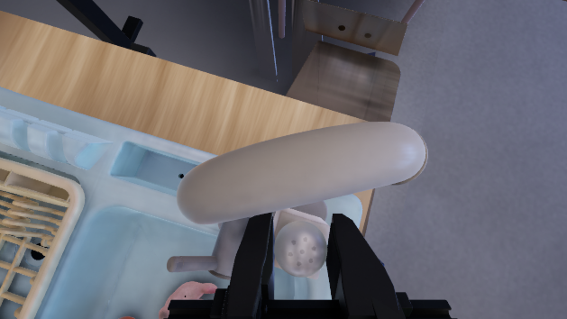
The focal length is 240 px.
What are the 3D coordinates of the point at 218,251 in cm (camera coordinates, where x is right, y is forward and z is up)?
(-4.3, 15.8, -6.1)

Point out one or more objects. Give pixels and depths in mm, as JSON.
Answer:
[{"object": "gray faucet knob", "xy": [213, 264], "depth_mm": 153}, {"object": "yellow dish rack", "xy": [50, 186], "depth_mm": 247}, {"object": "gray faucet spout", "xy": [217, 197], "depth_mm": 60}]

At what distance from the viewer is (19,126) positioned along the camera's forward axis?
8.17 inches

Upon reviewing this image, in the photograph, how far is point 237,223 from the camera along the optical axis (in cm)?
15.9

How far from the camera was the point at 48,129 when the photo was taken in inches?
8.18

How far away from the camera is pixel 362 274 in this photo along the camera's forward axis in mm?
86

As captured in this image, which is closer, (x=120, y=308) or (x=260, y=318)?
(x=260, y=318)

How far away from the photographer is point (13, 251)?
25.6 centimetres

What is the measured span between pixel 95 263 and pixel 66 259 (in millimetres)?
26

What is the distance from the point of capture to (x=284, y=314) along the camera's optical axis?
86 mm

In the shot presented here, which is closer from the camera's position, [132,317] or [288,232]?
[288,232]

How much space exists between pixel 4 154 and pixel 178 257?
257 millimetres

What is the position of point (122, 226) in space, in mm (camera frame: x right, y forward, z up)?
(-165, 245, -69)

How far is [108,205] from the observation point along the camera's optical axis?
0.703 feet

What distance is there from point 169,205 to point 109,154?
75mm

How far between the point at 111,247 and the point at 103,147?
102 mm

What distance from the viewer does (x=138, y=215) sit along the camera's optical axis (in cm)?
25.5

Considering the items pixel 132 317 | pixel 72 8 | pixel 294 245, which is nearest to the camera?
pixel 294 245
